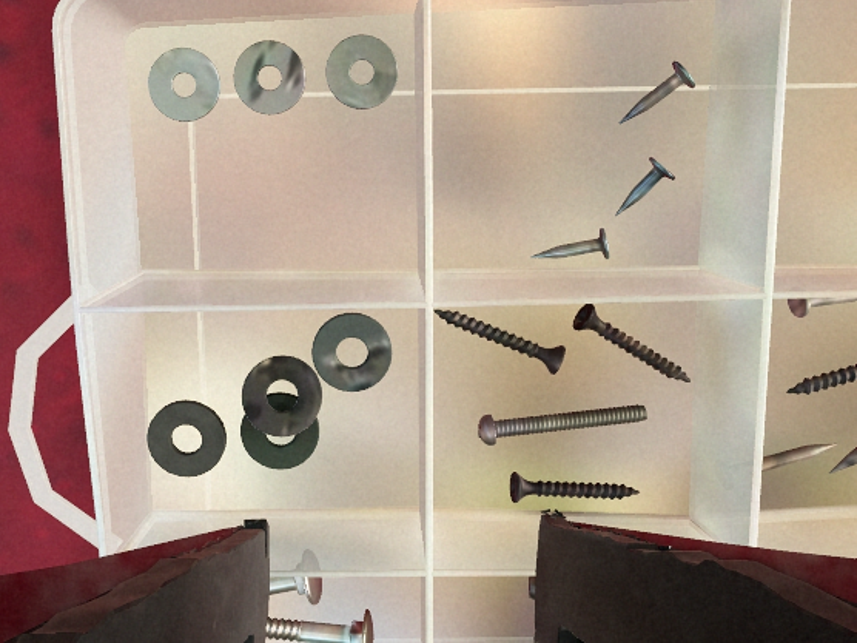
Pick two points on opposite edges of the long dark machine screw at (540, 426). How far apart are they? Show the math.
Physical size ≈ 3.5 cm
Edges: (477, 431), (647, 419)
Size in the image = √((647 - 477)² + (431 - 419)²) = 170 px
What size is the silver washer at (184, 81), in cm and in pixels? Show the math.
Physical size ≈ 1.4 cm
Edges: (184, 47), (184, 121)
Size in the image = 121 - 47 = 74 px
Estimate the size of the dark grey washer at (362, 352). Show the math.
Physical size ≈ 1.7 cm
Edges: (311, 352), (393, 352)
Size in the image = 393 - 311 = 82 px
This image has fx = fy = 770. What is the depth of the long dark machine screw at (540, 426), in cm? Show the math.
Depth = focal length × physical size / size in the image = 770 × 3.5 / 170 = 15.9 cm
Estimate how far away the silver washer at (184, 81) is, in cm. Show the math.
Depth = focal length × physical size / size in the image = 770 × 1.4 / 74 = 14.6 cm
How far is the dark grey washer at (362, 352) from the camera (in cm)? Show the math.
Depth = focal length × physical size / size in the image = 770 × 1.7 / 82 = 16.0 cm
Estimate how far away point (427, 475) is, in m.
0.137
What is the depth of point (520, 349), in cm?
15.5
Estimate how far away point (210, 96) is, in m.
0.150
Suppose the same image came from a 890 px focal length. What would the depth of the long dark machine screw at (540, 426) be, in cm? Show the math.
Depth = focal length × physical size / size in the image = 890 × 3.5 / 170 = 18.3 cm
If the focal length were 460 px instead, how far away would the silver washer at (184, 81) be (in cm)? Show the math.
Depth = focal length × physical size / size in the image = 460 × 1.4 / 74 = 8.7 cm
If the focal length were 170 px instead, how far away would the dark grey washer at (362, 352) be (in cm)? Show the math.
Depth = focal length × physical size / size in the image = 170 × 1.7 / 82 = 3.5 cm
